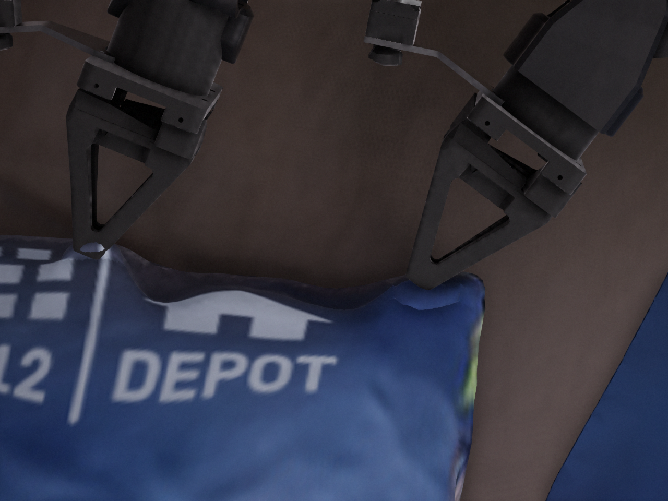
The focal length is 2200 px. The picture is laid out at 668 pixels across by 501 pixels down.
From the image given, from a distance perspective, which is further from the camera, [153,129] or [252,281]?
[252,281]

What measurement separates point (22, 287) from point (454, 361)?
229 mm

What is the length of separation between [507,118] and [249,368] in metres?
0.186

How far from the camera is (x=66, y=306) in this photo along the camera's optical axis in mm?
1146

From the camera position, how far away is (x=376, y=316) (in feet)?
3.776

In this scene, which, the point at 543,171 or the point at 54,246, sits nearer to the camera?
the point at 543,171

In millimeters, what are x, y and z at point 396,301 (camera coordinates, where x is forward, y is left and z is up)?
(1155, -33, -27)

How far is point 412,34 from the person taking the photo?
3.696 feet

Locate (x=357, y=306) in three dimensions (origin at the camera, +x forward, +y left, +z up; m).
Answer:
(1.183, -0.012, -0.030)

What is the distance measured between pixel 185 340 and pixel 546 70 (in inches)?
9.12

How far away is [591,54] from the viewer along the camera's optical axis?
109.6 centimetres

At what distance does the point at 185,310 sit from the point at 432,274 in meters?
0.130

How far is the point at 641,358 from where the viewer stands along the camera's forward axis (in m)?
1.179

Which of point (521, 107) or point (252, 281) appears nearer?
point (521, 107)

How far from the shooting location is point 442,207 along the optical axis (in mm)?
1133

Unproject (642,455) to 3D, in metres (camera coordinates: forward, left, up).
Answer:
(1.161, -0.163, -0.108)

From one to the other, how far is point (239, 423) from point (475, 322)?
136 millimetres

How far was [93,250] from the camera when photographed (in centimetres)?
114.6

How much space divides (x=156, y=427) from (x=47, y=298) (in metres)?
0.089

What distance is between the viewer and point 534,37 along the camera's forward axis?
3.617ft

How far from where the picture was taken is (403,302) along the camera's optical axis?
1.149m
